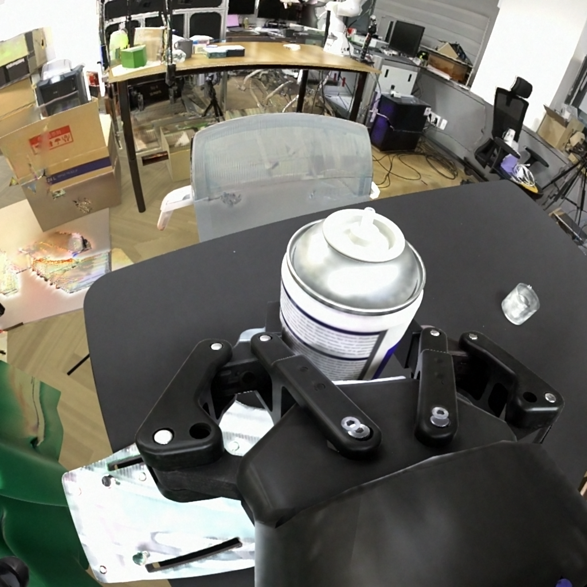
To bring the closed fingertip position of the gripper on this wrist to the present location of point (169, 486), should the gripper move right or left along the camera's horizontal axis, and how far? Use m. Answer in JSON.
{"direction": "left", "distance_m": 0.056}

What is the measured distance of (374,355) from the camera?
0.118 m

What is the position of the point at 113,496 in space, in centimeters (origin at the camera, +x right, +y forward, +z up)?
(-17.8, 21.8, -20.1)

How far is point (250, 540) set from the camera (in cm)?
21.9

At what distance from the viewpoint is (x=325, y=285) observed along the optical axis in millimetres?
103

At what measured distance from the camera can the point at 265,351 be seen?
110 mm

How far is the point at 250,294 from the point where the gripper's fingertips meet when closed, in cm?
25.9

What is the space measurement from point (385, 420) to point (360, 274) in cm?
4.7

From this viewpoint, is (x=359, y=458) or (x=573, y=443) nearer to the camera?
(x=359, y=458)

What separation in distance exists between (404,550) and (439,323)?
0.456 m

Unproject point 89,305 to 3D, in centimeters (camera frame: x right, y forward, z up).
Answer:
(-29.1, 36.7, -1.8)

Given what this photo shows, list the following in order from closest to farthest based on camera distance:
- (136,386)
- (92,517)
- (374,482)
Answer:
(374,482), (92,517), (136,386)

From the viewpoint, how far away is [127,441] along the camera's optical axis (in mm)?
276

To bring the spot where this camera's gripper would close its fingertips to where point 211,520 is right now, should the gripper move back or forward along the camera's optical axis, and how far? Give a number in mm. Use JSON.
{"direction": "forward", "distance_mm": 55}

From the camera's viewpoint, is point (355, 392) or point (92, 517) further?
point (92, 517)

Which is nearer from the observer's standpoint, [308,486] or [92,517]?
[308,486]

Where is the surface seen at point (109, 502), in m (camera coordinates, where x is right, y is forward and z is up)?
(-0.183, 0.213, -0.207)

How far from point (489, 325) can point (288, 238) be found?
1.223ft

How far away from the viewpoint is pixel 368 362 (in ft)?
0.399

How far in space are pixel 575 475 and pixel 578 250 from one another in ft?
2.516

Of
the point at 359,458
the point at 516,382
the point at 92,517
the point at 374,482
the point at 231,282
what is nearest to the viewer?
the point at 374,482

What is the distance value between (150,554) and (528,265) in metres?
0.849

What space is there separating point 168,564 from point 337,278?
329 millimetres

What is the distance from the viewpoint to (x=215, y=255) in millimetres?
451

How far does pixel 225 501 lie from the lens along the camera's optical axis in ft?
0.786

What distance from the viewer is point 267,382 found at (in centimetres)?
12.1

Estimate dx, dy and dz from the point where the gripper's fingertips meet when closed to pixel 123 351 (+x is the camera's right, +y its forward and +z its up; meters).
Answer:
(-0.235, 0.167, -0.062)
